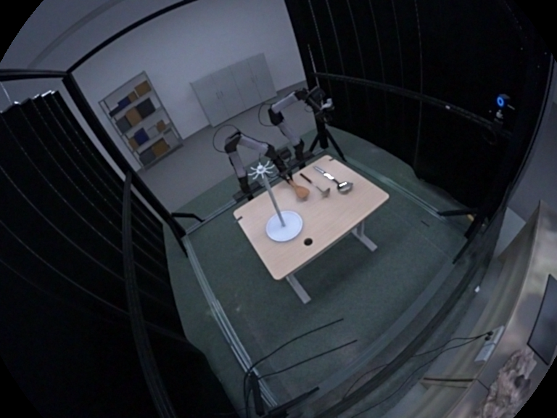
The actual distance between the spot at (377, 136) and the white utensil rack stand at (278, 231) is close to 1.87 metres.
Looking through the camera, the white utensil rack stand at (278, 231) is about 1.19 metres away.
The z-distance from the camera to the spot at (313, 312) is 1.41 metres.
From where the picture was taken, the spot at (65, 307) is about 0.55 metres away.
